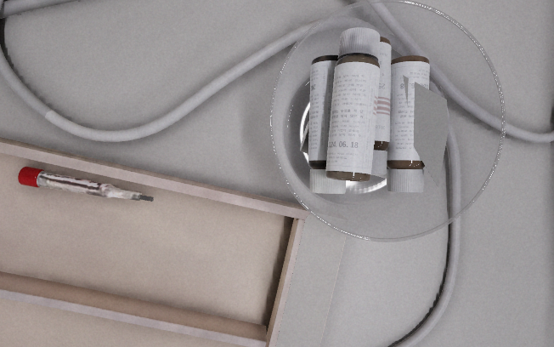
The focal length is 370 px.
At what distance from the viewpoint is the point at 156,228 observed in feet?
0.81

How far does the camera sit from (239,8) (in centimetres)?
24.9

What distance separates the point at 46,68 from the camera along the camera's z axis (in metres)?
0.24

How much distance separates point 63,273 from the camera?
247 millimetres

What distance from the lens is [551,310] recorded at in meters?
0.26

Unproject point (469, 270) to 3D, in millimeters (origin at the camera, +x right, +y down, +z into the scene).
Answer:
(138, 70, 259)

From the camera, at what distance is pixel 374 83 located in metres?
0.19

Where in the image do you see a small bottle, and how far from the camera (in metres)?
[342,154], 0.184 metres

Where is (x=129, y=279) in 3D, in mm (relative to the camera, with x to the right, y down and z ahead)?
(-98, 71, 248)

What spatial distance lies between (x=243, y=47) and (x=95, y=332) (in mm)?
215

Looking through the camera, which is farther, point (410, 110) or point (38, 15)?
point (38, 15)

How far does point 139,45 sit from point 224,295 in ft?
0.58

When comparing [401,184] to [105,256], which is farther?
[105,256]

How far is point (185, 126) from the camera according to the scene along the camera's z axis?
249 millimetres

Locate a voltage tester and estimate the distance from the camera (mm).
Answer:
(76, 184), 235 mm

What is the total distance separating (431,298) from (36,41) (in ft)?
1.04

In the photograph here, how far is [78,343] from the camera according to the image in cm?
24.8

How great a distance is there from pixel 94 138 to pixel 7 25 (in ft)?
0.31

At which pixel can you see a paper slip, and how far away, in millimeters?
[435, 114], 204 millimeters
